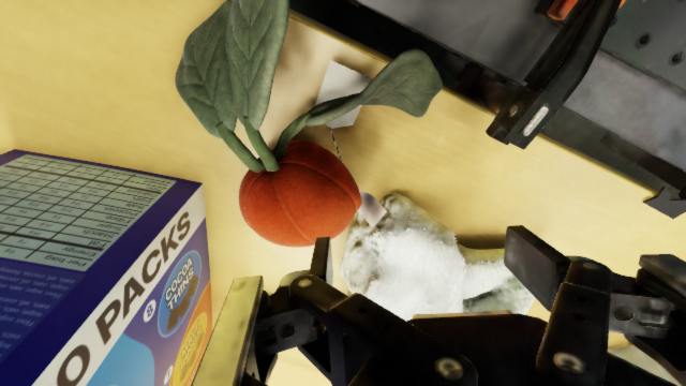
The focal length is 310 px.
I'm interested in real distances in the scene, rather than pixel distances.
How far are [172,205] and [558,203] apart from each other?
31.3cm

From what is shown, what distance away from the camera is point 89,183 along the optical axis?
0.242 meters

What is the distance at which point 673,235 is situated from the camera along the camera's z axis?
27.5 centimetres

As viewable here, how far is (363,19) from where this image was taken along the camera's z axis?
844mm

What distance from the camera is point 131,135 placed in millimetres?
252

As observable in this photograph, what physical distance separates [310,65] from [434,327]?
185 millimetres

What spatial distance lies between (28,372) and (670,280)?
24.4cm

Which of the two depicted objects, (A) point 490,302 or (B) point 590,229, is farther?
(B) point 590,229

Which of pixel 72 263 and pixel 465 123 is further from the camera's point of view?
pixel 465 123

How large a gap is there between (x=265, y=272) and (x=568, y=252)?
0.293m

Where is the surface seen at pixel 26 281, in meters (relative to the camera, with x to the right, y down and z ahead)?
(-0.170, 0.047, 0.168)

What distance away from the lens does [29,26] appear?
213mm

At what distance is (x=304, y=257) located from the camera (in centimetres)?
31.2

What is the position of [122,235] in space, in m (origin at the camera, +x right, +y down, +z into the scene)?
(-0.145, 0.028, 0.207)

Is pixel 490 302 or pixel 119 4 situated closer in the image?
pixel 119 4

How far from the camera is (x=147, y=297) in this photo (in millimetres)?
215

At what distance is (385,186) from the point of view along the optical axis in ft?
0.865

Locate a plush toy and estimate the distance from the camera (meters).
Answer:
[223,65], 0.180 meters
